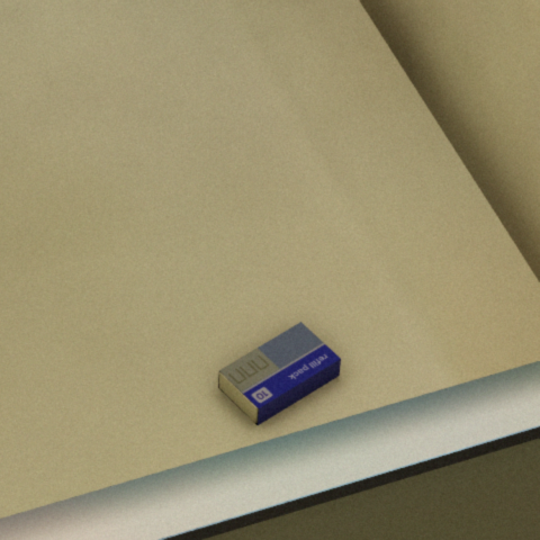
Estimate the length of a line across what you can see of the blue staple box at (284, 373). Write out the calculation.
Physical size ≈ 3.4 cm
Endpoints: (266, 343), (300, 399)
Size in pixels = sqrt((300 - 266)^2 + (399 - 343)^2) = 66 px
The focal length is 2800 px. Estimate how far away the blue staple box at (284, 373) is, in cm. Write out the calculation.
Depth = focal length * physical size / size in pixels = 2800 * 3.4 / 66 = 144.2 cm
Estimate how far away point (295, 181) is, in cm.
153.9
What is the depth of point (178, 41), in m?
1.61
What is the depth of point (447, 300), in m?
1.48
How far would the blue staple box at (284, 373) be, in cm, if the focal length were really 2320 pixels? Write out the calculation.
Depth = focal length * physical size / size in pixels = 2320 * 3.4 / 66 = 119.5 cm
